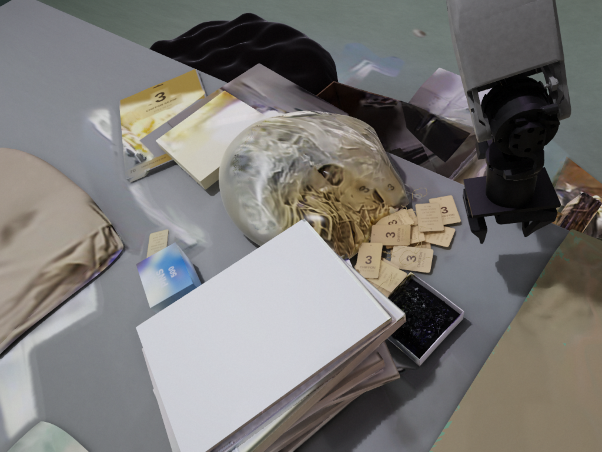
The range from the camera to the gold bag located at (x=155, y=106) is 1161 millimeters.
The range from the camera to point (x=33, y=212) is 975 millimeters.
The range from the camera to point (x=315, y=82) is 1398 millimeters.
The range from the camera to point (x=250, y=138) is 783 millimeters.
